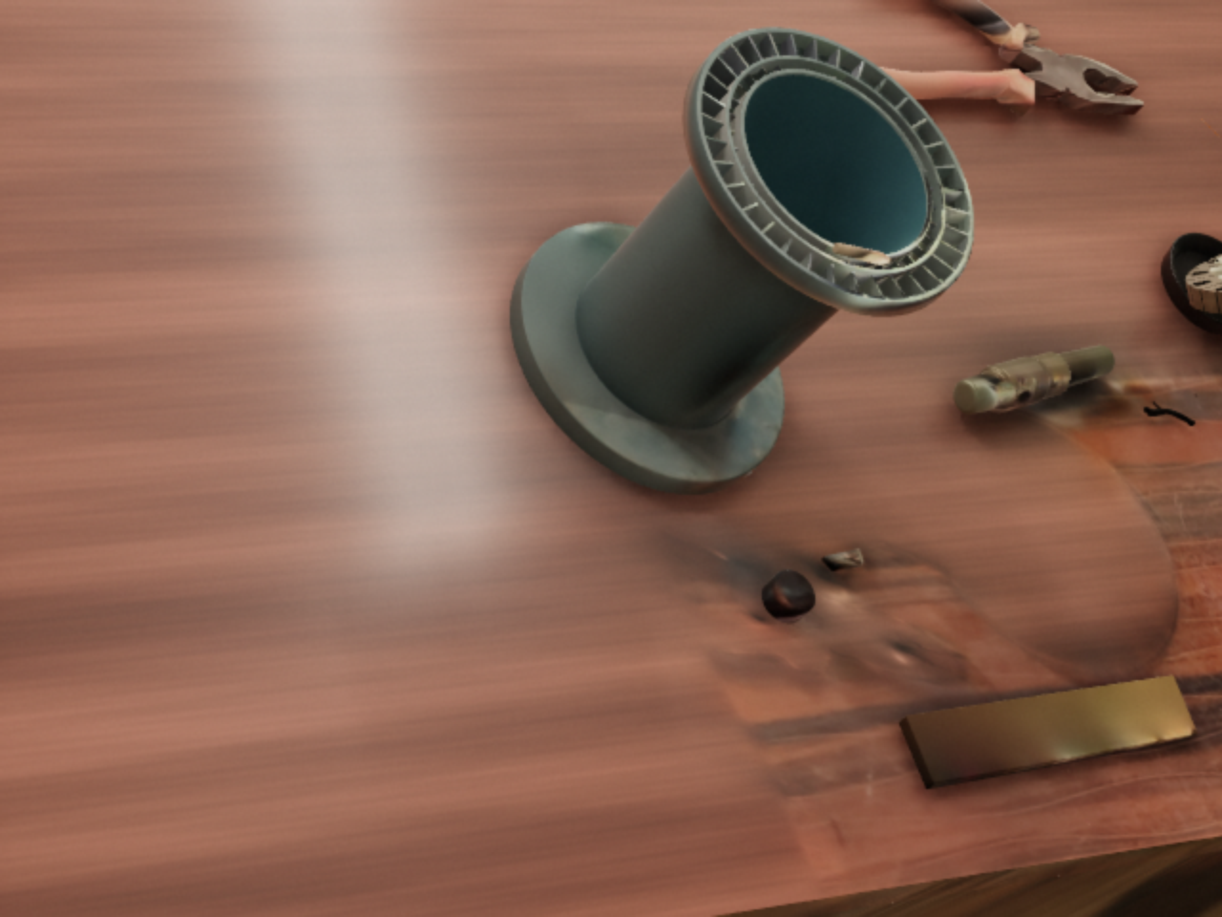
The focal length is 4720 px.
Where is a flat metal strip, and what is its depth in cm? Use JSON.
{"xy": [999, 732], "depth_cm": 229.7}
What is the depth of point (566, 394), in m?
2.248
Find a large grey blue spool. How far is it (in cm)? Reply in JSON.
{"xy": [606, 350], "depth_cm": 225.6}
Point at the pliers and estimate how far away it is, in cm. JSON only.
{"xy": [1054, 81], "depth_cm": 259.3}
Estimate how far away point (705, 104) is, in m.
2.172
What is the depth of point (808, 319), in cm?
221.2
